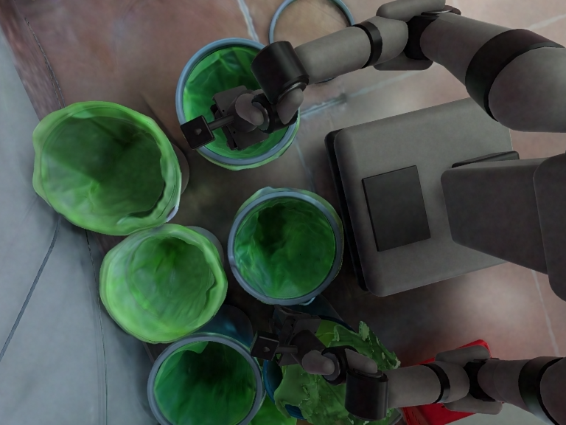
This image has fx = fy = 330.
1. Is the distance from the camera to the green lined bucket at pixel (180, 296) smaller than the distance from the camera to the spot at (358, 36)? True or false?
false
2. I want to know how far the spot at (522, 108) is from the camera.
about 31.9 centimetres
3. What is the depth value of the spot at (124, 304)?
about 77.5 centimetres
4. Give me the range from the camera to the spot at (511, 115).
about 33.1 centimetres
5. I need to know if the spot at (368, 181) is closer than 70 centimetres to the camera. True or false?
false
6. Depth of the spot at (404, 251) from the viewer?
about 86.5 centimetres
7. Tell me the distance from the camera to the spot at (114, 170).
about 90.9 centimetres
8. How far would I have to move to get from the green lined bucket at pixel (180, 296) to the spot at (404, 251) in a straight line?
about 62.7 centimetres
